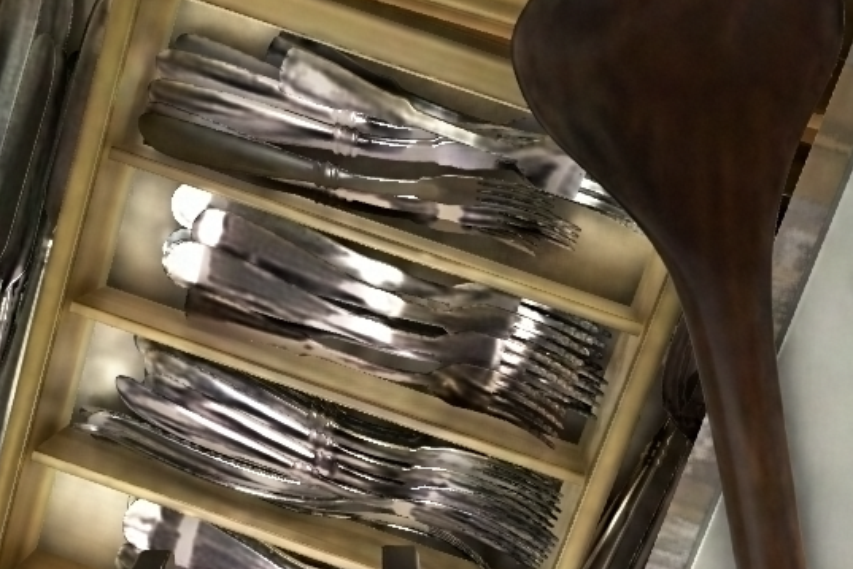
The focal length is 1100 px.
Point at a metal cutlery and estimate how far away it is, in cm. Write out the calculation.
Position in the image: (154, 124)
Opposite edges: (139, 132), (552, 211)
Apparent size = √((552 − 139)² + (211 − 132)²) = 420 px
True size ≈ 17.2 cm
Distance from the camera = focal length × true size ÷ apparent size = 1100 × 17.2 ÷ 420 = 45.0 cm
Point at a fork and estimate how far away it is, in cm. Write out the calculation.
Position in the image: (486, 352)
Opposite edges: (166, 257), (573, 386)
Apparent size = √((573 − 166)² + (386 − 257)²) = 427 px
True size ≈ 17.9 cm
Distance from the camera = focal length × true size ÷ apparent size = 1100 × 17.9 ÷ 427 = 46.1 cm
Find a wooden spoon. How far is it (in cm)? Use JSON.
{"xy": [661, 73], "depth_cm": 25.9}
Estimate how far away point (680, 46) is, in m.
0.257
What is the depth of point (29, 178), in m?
0.467
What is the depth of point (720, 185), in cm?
25.9
